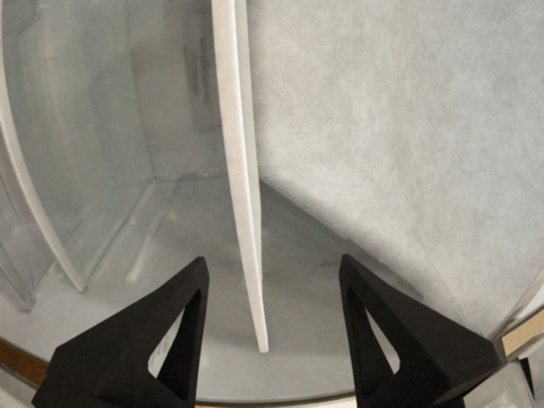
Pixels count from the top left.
<question>What is the distance between the camera and the white strip at [236, 78]?</question>
<answer>Around 8.3 cm.</answer>
<question>Tell me the distance between the camera and the spot at pixel [204, 77].</question>
<answer>Around 41.3 cm.</answer>
<question>Is the separation between the spot at pixel [364, 80] and the camera under 80 cm?</question>
<answer>Yes.</answer>
<question>Estimate the true distance between the spot at pixel [192, 212] and the white strip at [236, 78].</question>
<answer>Around 34.1 cm.</answer>
